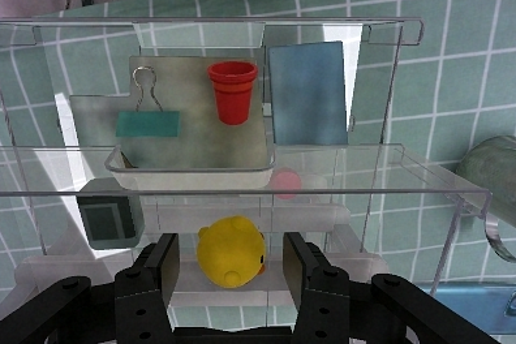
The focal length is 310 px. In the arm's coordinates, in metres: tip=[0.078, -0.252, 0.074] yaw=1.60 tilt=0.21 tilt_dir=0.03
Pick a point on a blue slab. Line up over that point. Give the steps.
Blue slab: pixel (301, 80)
Where the gripper would land: (231, 232)
Gap right in the picture ≈ 0.042 m
Gap up in the picture ≈ 0.074 m
Picture right, in the arm's axes = (cos(yaw), sin(yaw)) = (cos(1.60), sin(1.60)) = (-0.029, 1.000)
Picture up, in the arm's axes = (-sin(yaw), cos(yaw)) = (-1.000, -0.029)
Move = gap right * picture right + gap up * picture up = 0.042 * (-0.029, 1.000) + 0.074 * (-1.000, -0.029) = (-0.075, 0.040) m
Goal = tip + move = (0.078, -0.252) + (-0.075, 0.040) = (0.003, -0.212) m
Length of the move = sqrt((-0.075)^2 + 0.040^2) = 0.085 m
Lined up to begin with (within 0.02 m)? 0.085 >= 0.02, so no
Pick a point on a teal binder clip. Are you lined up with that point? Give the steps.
Teal binder clip: pixel (160, 119)
Where the gripper would land: (231, 232)
Gap right in the picture ≈ -0.045 m
Gap up in the picture ≈ 0.049 m
Picture right, in the arm's axes = (cos(yaw), sin(yaw)) = (cos(1.60), sin(1.60)) = (-0.029, 1.000)
Picture up, in the arm's axes = (-sin(yaw), cos(yaw)) = (-1.000, -0.029)
Move = gap right * picture right + gap up * picture up = -0.045 * (-0.029, 1.000) + 0.049 * (-1.000, -0.029) = (-0.048, -0.046) m
Goal = tip + move = (0.078, -0.252) + (-0.048, -0.046) = (0.030, -0.298) m
Length of the move = sqrt((-0.048)^2 + (-0.046)^2) = 0.066 m
Lined up (within 0.02 m)? 0.066 >= 0.02, so no
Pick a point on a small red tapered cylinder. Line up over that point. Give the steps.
Small red tapered cylinder: pixel (240, 86)
Where the gripper would land: (231, 232)
Gap right in the picture ≈ 0.005 m
Gap up in the picture ≈ 0.072 m
Picture right, in the arm's axes = (cos(yaw), sin(yaw)) = (cos(1.60), sin(1.60)) = (-0.029, 1.000)
Picture up, in the arm's axes = (-sin(yaw), cos(yaw)) = (-1.000, -0.029)
Move = gap right * picture right + gap up * picture up = 0.005 * (-0.029, 1.000) + 0.072 * (-1.000, -0.029) = (-0.072, 0.003) m
Goal = tip + move = (0.078, -0.252) + (-0.072, 0.003) = (0.006, -0.249) m
Length of the move = sqrt((-0.072)^2 + 0.003^2) = 0.072 m
Lined up to begin with (within 0.02 m)? 0.072 >= 0.02, so no
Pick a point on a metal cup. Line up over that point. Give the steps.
Metal cup: pixel (515, 175)
Where the gripper would land: (231, 232)
Gap right in the picture ≈ 0.223 m
Gap up in the picture ≈ -0.001 m
Picture right, in the arm's axes = (cos(yaw), sin(yaw)) = (cos(1.60), sin(1.60)) = (-0.029, 1.000)
Picture up, in the arm's axes = (-sin(yaw), cos(yaw)) = (-1.000, -0.029)
Move = gap right * picture right + gap up * picture up = 0.223 * (-0.029, 1.000) + (-0.001) * (-1.000, -0.029) = (-0.005, 0.223) m
Goal = tip + move = (0.078, -0.252) + (-0.005, 0.223) = (0.073, -0.029) m
Length of the move = sqrt((-0.005)^2 + 0.223^2) = 0.223 m
Lined up to begin with (within 0.02 m)? 0.223 >= 0.02, so no
